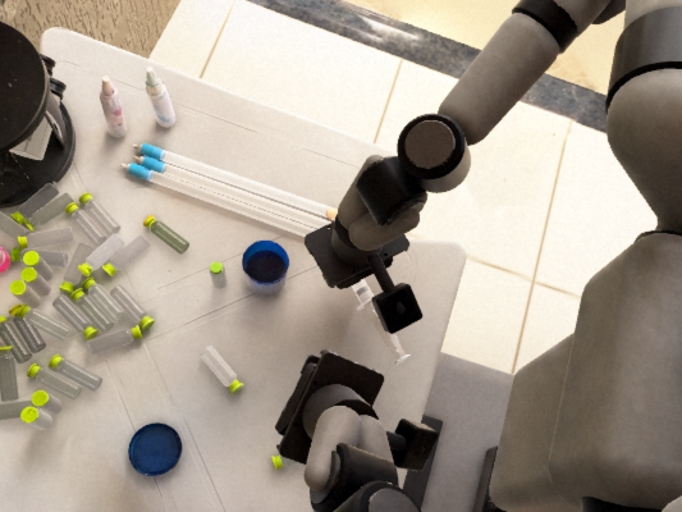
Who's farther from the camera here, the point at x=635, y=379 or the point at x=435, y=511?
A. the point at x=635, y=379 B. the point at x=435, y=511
B.
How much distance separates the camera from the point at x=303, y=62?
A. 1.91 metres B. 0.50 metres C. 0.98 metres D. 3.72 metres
A.
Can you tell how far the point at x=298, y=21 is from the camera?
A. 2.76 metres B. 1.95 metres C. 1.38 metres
B.
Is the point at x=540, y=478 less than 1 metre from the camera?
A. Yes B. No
A.
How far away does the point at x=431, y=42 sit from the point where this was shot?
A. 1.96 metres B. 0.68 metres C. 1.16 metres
A.
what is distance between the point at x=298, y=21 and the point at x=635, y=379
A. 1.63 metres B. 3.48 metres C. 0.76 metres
A.
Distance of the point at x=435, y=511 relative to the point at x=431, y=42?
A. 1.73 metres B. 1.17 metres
B.
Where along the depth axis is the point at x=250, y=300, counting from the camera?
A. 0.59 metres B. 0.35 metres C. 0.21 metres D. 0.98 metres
D.
